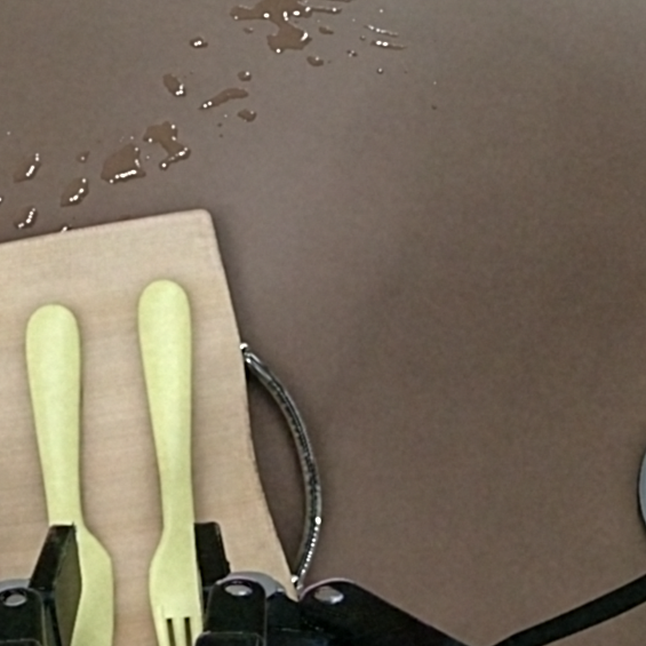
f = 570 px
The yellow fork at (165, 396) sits 0.215m from the camera.
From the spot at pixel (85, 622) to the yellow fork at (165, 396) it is 0.095m.
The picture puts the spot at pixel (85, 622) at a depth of 0.180m.
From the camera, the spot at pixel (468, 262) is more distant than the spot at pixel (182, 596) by 0.108m.
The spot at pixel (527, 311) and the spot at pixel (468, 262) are 0.042m apart.
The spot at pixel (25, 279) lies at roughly 0.224m from the camera.
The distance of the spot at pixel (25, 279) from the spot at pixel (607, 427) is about 0.305m.
